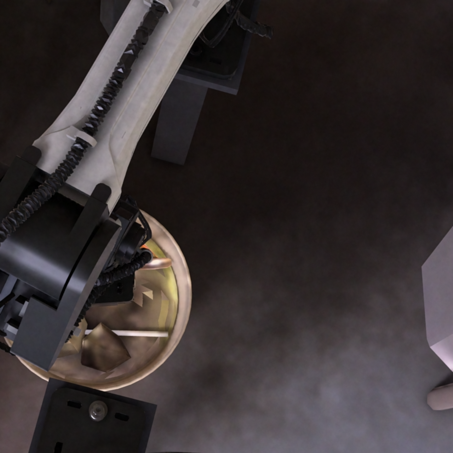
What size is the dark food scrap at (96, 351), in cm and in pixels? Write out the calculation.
Actual size: about 5.1 cm
Edges: (80, 362), (120, 337)
Size in pixels = sqrt((120 - 80)^2 + (362 - 337)^2) = 47 px
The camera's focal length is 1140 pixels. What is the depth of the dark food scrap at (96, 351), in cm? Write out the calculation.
Depth = focal length * actual size / size in pixels = 1140 * 5.1 / 47 = 123.7 cm
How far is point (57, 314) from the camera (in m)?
0.736
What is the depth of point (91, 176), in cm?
72.7
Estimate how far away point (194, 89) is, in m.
1.146
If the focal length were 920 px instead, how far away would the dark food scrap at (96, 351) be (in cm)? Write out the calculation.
Depth = focal length * actual size / size in pixels = 920 * 5.1 / 47 = 99.8 cm
